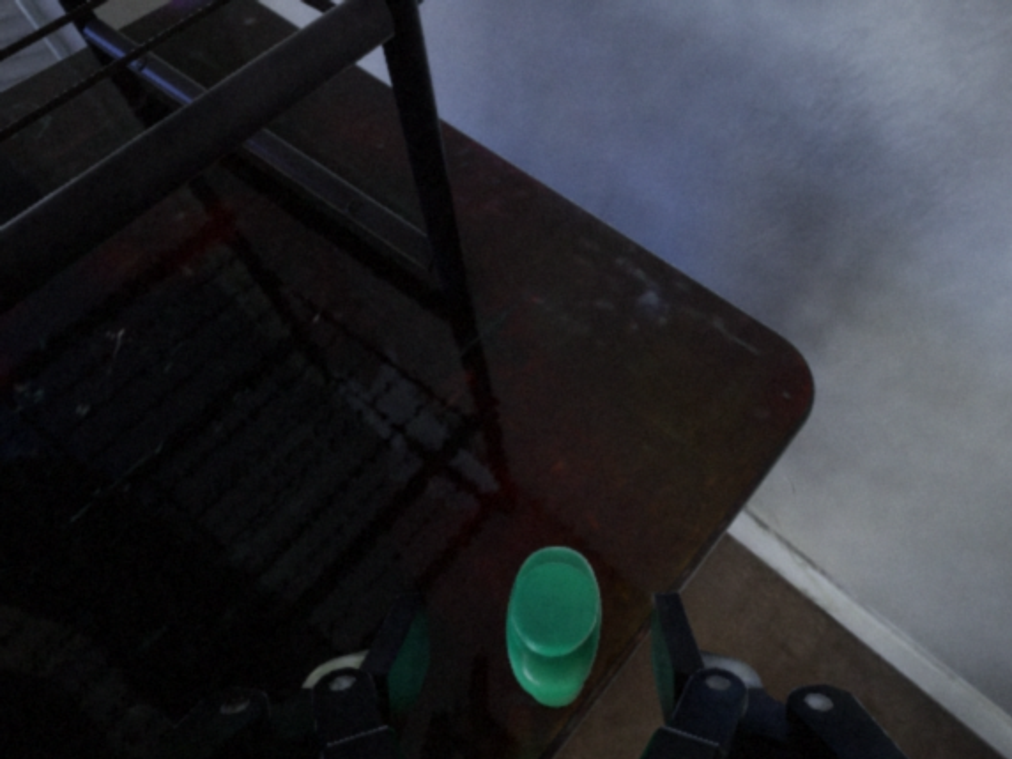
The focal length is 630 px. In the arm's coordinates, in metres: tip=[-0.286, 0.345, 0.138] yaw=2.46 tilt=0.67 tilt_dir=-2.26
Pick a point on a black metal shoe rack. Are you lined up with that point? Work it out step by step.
Black metal shoe rack: at (289, 69)
Going straight down, the gripper lands at: (545, 643)
Offset right in the image ≈ -0.071 m
Offset up in the image ≈ 0.135 m
Image right, in the arm's axes = (cos(yaw), sin(yaw)) = (cos(2.46), sin(2.46)) = (-0.777, 0.630)
Image up, in the arm's axes = (-sin(yaw), cos(yaw)) = (-0.630, -0.777)
Move = offset right × image right + offset up × image up = -0.071 × (-0.777, 0.630) + 0.135 × (-0.630, -0.777) = (-0.030, -0.150) m
New position = tip + move = (-0.286, 0.345) + (-0.030, -0.150) = (-0.316, 0.195) m
Length of the move = √((-0.030)² + (-0.150)²) = 0.153 m
Lined up (within 0.02 m)? 0.153 ≥ 0.02, so no
